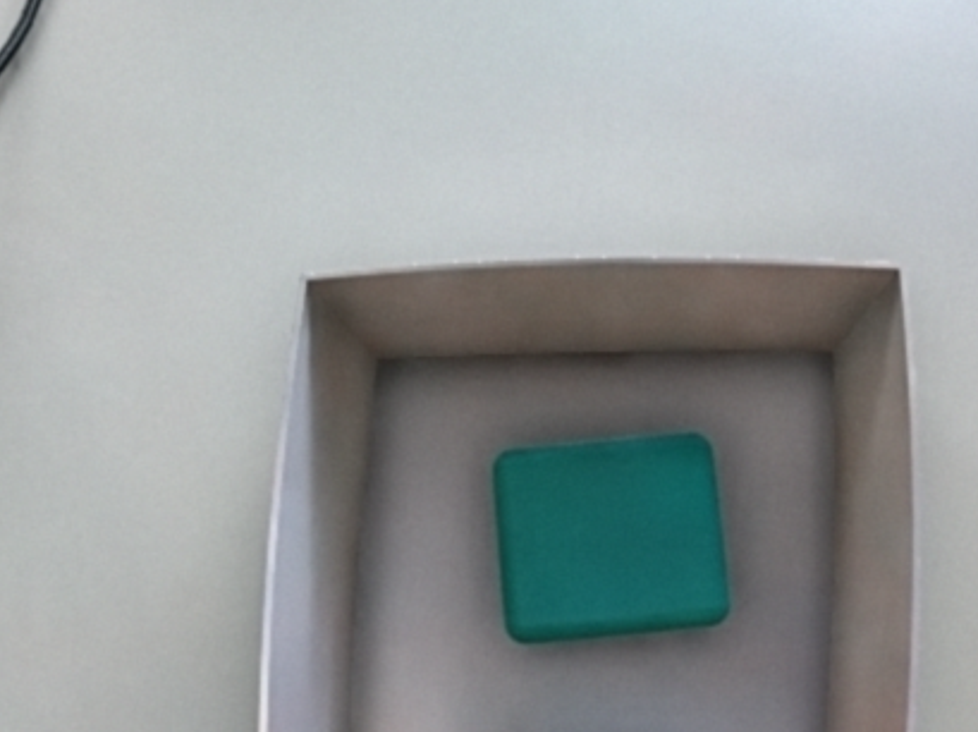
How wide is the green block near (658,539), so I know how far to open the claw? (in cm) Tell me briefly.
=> The width across the green block near (658,539) works out to 4.7 cm.
